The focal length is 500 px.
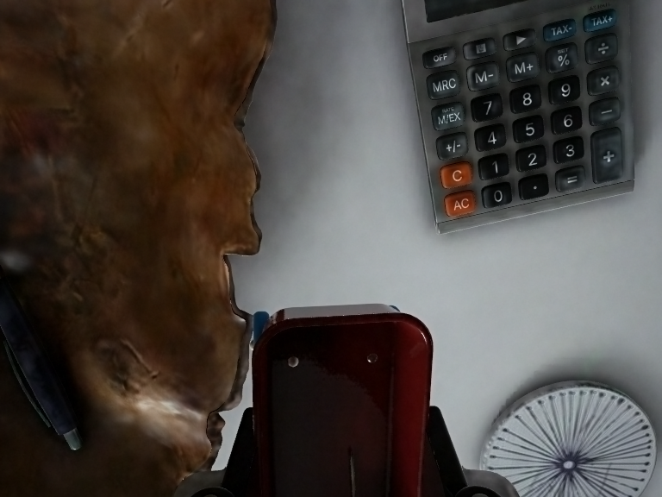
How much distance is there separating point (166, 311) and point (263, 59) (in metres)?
0.120

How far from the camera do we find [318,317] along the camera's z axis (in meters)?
0.129

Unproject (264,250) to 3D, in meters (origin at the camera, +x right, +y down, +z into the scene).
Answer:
(-0.034, 0.001, 0.258)

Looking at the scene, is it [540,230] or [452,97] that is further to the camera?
[540,230]

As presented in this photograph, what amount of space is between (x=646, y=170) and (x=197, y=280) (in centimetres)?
22.8

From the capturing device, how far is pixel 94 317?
243 millimetres

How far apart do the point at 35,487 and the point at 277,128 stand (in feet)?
0.681

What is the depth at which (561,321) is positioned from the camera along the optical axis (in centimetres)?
27.5

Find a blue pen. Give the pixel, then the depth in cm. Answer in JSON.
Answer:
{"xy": [39, 365], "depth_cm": 23.4}

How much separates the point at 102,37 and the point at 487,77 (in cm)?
16.9

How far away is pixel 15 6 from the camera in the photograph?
211mm

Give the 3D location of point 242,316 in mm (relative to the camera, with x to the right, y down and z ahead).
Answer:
(-38, 29, 216)

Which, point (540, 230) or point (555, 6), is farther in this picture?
point (540, 230)

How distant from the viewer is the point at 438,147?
0.761ft

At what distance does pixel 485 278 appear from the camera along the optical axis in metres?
0.266

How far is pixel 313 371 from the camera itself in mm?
152

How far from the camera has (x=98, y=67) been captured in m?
0.222

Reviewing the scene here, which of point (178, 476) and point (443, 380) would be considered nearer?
point (178, 476)
